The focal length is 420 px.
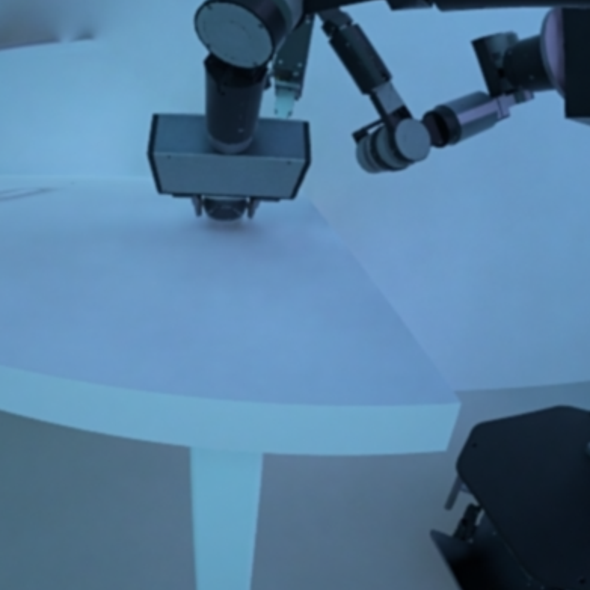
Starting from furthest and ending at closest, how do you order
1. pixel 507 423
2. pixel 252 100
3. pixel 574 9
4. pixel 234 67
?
pixel 507 423 > pixel 574 9 > pixel 252 100 > pixel 234 67

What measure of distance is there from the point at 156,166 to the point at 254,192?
10.3 centimetres

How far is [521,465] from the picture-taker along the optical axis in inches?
28.10

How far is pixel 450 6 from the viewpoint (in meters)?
0.167

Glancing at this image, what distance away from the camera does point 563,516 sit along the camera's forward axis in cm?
56.8

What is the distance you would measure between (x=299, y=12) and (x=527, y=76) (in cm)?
69.8

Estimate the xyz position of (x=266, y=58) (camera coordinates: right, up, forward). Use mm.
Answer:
(-15, 140, 223)

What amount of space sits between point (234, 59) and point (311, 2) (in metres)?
0.062

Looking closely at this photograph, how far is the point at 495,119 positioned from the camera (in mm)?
760

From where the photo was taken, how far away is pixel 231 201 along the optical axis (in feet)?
1.546

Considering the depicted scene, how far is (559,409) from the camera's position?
89.4cm

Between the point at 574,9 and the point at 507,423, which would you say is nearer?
the point at 574,9

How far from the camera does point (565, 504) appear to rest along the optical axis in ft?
1.952

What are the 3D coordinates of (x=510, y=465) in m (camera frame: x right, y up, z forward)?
(0.426, -0.345, 0.717)

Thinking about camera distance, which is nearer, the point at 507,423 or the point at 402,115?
the point at 402,115

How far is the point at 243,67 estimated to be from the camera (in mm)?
238

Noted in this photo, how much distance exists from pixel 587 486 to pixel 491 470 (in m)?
0.210

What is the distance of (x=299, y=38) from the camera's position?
0.498 m

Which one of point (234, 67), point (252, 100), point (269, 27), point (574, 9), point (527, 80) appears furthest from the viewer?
point (527, 80)

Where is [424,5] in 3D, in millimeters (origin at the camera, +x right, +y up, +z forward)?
(74, 150, 180)

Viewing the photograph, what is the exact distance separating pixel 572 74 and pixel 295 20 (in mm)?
583

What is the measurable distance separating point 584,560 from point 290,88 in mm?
864

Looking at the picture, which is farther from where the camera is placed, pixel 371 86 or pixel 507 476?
pixel 507 476
